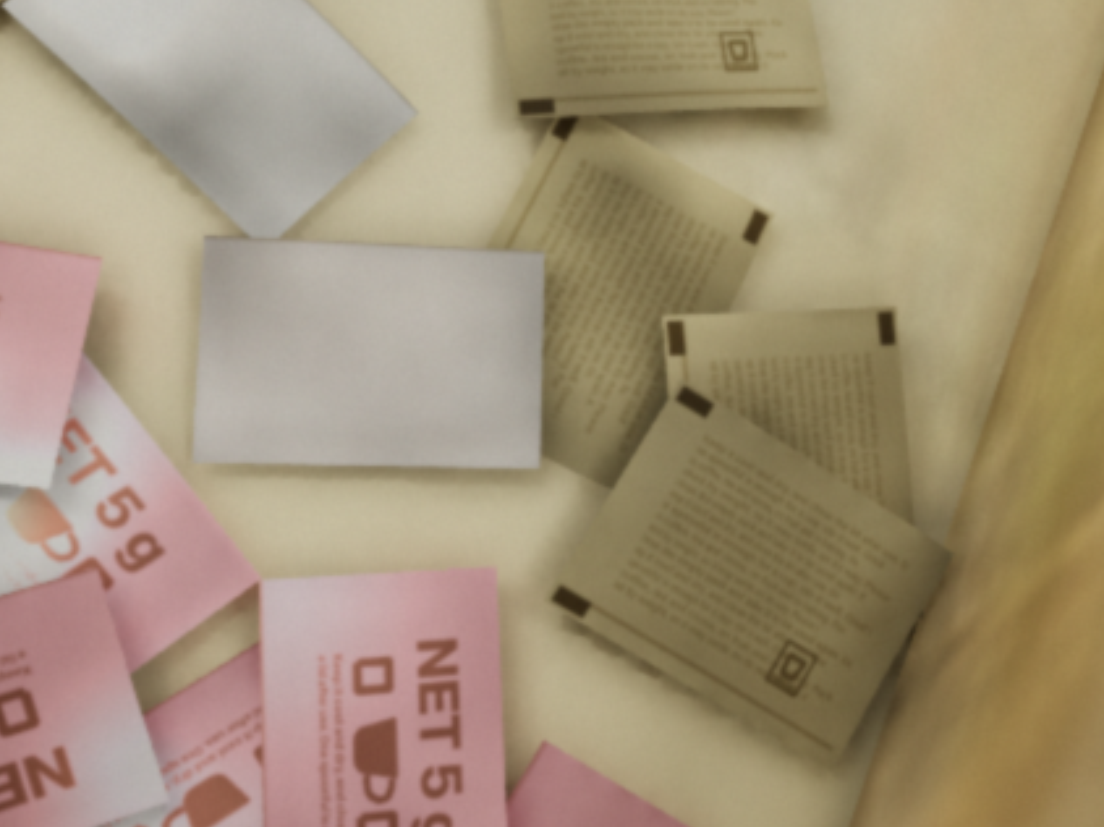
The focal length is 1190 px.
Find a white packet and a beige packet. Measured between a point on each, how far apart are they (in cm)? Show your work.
White packet: pixel (430, 341), depth ~ 20.8 cm
Beige packet: pixel (838, 590), depth ~ 21.9 cm
Offset in the image plane ~ 8.5 cm
Depth offset = 21.9 - 20.8 = 1.1 cm
Distance = sqrt(offset in the image plane**2 + depth offset**2) = sqrt(8.5**2 + 1.1**2) = 8.6 cm
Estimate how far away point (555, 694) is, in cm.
21.2
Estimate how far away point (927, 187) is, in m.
0.24
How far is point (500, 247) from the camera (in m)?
0.22
